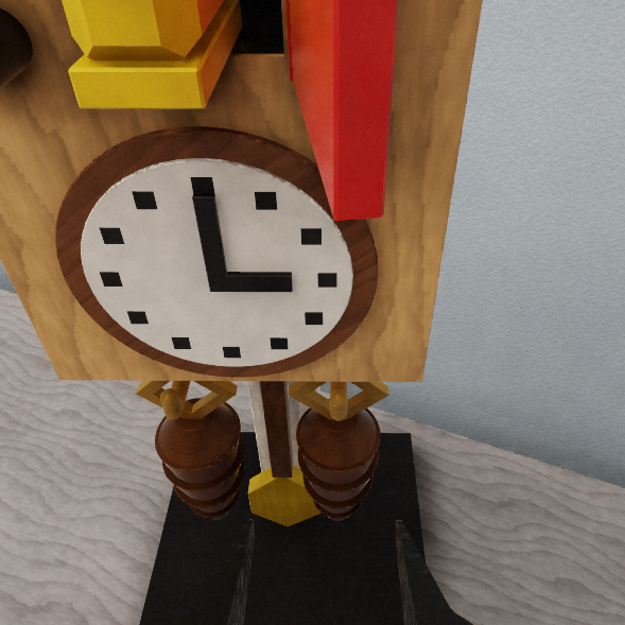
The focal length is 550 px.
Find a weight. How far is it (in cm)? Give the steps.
Position in the image: (342, 461)
Edges: (298, 450), (378, 451)
Size in the image = sqrt((378 - 298)^2 + (451 - 450)^2) = 80 px
True size ≈ 2.1 cm
Distance from the camera = focal length * true size / size in the image = 550 * 2.1 / 80 = 14.4 cm
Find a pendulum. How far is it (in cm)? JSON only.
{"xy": [296, 505], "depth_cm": 20.1}
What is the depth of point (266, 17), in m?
0.079
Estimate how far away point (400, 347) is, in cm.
9.9
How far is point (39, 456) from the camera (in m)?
0.274
